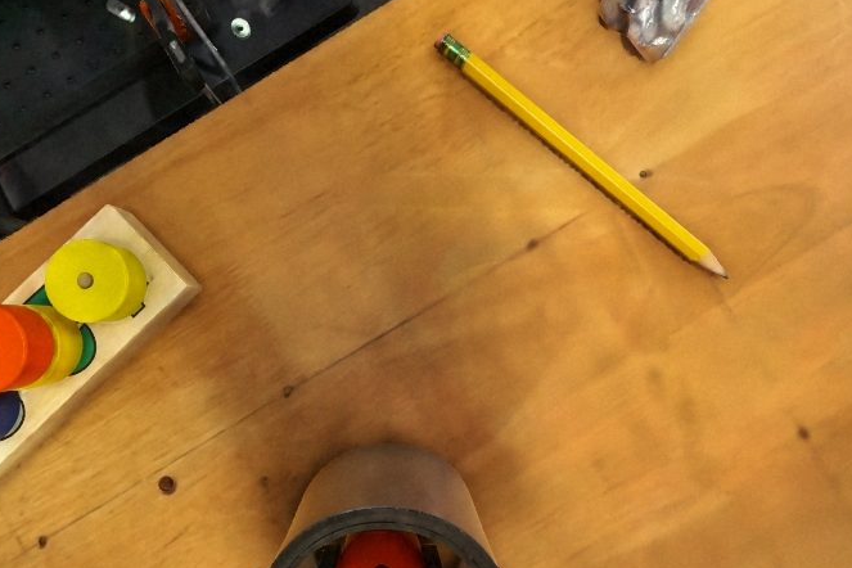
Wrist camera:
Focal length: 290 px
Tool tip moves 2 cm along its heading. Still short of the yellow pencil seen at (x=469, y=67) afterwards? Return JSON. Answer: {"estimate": false}
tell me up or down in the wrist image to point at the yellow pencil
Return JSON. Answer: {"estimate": "up"}
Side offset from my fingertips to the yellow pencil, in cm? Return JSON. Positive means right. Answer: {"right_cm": 4.2}
